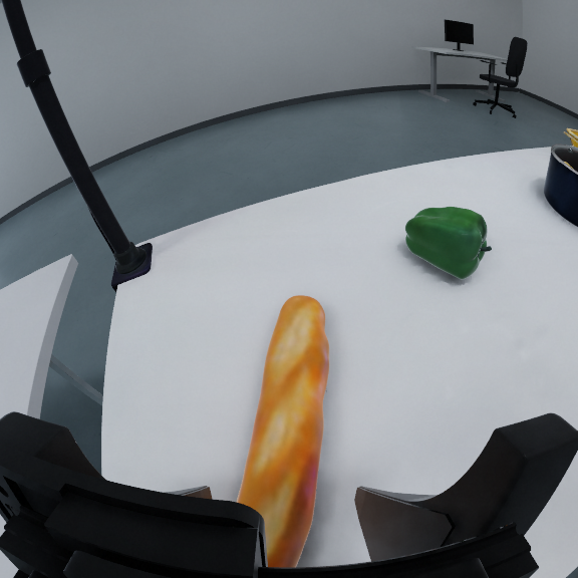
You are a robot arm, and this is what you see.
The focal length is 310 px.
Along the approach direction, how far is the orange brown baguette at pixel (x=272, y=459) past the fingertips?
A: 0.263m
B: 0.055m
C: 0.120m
B
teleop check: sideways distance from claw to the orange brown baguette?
left 0.008m
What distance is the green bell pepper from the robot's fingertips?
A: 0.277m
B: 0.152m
A
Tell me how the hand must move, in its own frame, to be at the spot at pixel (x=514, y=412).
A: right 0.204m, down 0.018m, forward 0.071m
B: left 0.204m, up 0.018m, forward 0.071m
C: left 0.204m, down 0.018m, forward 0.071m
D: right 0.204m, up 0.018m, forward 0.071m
A
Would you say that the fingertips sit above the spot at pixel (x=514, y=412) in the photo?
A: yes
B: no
B
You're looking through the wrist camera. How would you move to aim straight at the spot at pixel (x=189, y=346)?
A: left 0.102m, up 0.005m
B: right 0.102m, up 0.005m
A
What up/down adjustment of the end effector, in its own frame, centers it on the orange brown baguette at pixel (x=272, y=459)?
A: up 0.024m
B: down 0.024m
B
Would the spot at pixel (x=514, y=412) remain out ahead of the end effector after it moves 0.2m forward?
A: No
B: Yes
A
